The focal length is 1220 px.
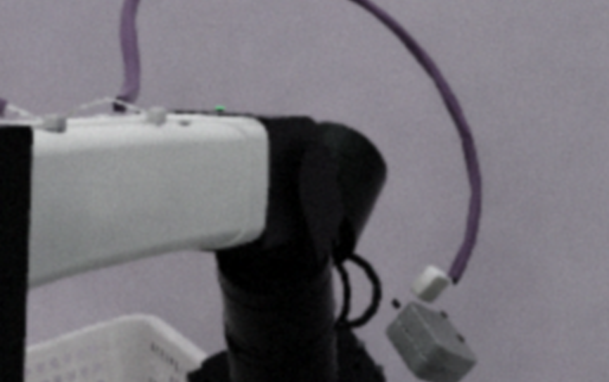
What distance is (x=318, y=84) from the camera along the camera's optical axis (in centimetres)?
90.7

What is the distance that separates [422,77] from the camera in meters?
0.831

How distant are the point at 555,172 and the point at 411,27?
15.2 cm

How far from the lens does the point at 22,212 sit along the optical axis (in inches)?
14.34

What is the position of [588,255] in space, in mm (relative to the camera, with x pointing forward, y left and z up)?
(749, -177, -40)

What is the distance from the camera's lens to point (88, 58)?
1.115 m

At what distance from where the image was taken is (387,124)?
2.825ft

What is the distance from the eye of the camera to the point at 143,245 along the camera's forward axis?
0.464m

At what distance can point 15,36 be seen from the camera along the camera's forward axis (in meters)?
1.198

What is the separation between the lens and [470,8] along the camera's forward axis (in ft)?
2.605

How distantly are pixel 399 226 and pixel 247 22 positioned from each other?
0.696 ft

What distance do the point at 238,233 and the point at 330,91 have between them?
1.288 feet

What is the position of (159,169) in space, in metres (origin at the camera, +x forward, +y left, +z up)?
(0.469, 0.053, 0.008)

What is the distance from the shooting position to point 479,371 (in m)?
0.826

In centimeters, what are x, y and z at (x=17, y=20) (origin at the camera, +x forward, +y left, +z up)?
(119.2, 26.8, 16.2)
